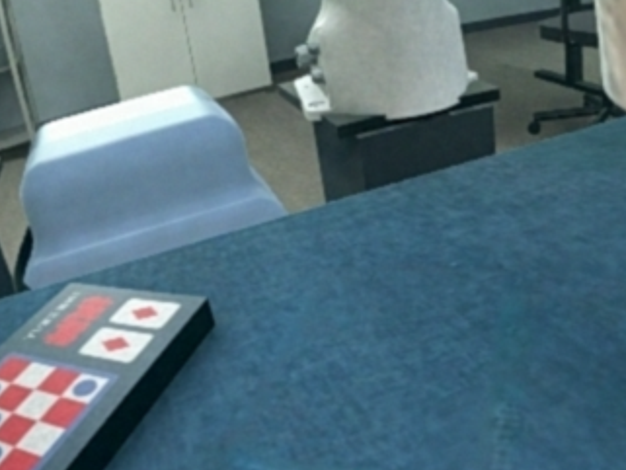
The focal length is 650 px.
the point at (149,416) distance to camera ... 10.9in
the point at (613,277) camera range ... 12.2in
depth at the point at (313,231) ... 16.3in
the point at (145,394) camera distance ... 10.8in
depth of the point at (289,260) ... 15.1in
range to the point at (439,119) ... 22.9in
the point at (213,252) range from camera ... 16.1in
